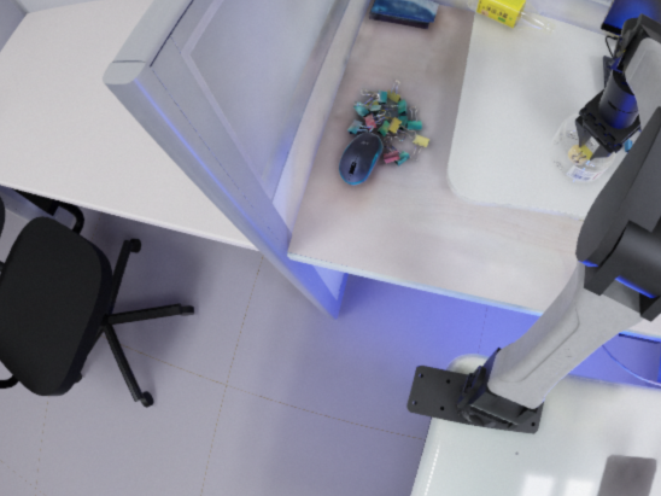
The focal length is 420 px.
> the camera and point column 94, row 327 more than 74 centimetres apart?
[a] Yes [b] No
a
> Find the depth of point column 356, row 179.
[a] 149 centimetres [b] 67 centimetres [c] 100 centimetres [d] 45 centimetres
b
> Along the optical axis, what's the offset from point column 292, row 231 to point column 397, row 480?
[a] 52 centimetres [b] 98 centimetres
a
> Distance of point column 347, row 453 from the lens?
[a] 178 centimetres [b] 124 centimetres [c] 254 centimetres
b
